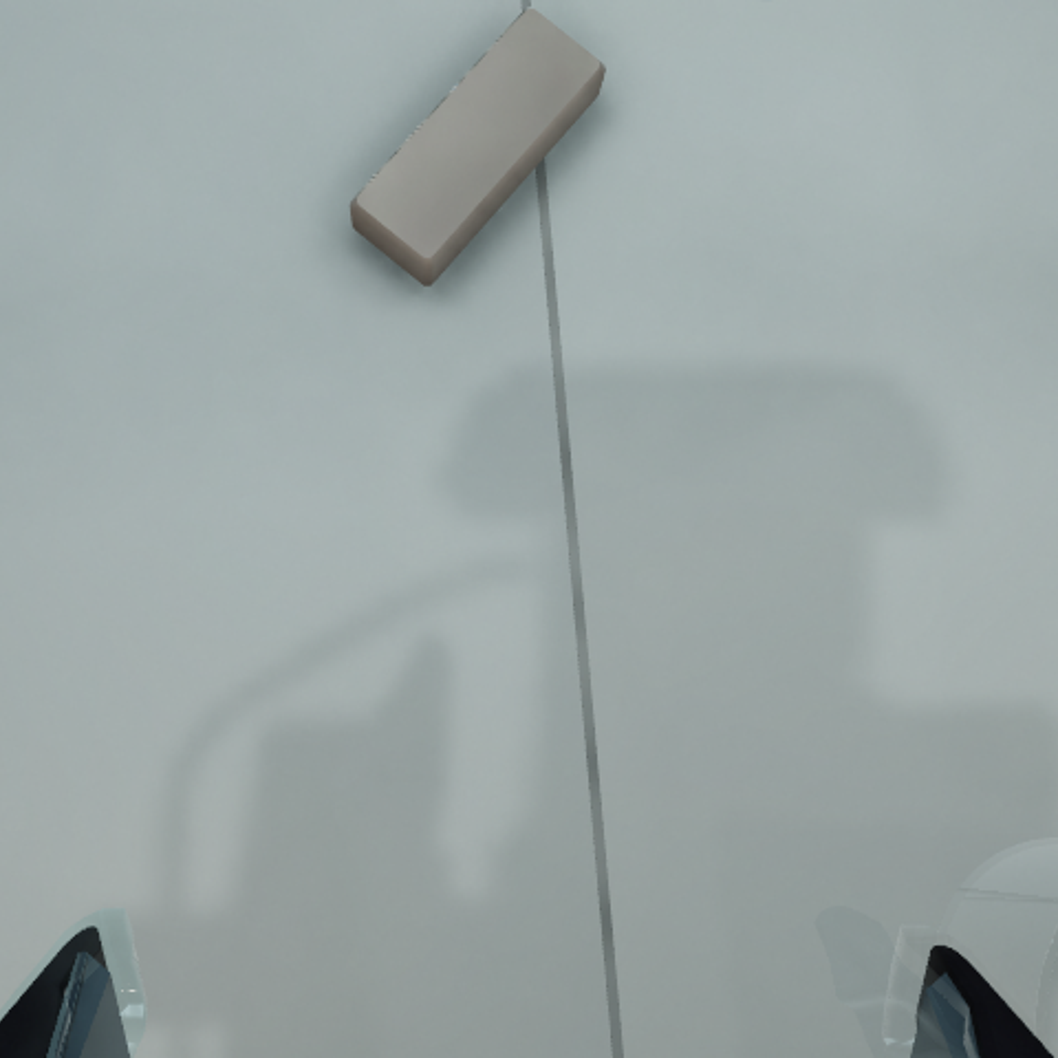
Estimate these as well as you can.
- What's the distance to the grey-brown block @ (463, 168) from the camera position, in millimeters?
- I'd estimate 238 mm.
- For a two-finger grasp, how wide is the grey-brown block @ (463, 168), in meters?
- Best guess: 0.020 m.
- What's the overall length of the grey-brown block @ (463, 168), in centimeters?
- Probably 5.2 cm.
